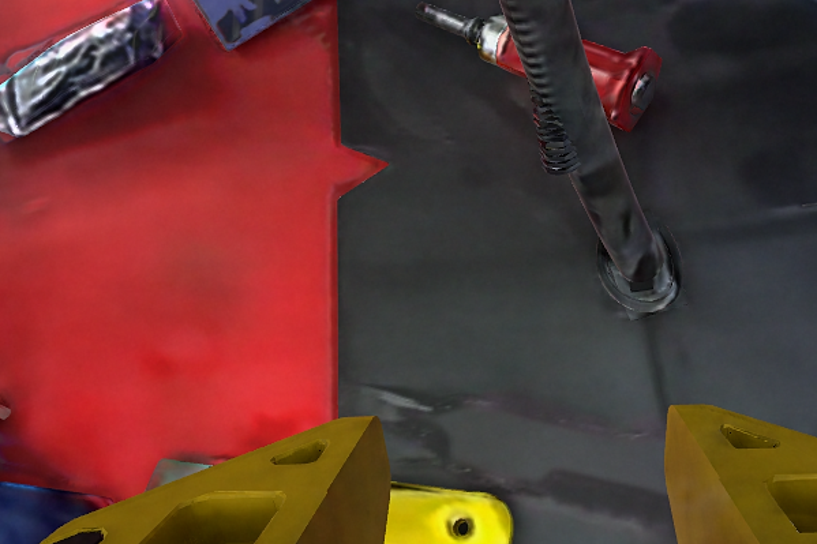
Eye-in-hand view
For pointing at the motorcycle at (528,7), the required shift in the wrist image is up.
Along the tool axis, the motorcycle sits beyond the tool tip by 18.4cm.
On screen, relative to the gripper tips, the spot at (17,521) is lower.
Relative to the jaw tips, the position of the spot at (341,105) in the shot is higher.
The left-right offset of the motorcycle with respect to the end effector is 0.4cm right.
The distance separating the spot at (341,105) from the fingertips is 39.9cm.
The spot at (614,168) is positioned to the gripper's right.
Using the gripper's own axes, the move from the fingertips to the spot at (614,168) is 4.4cm right, 6.1cm down and 21.7cm forward.
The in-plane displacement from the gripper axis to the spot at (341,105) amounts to 11.3cm left and 8.9cm down.
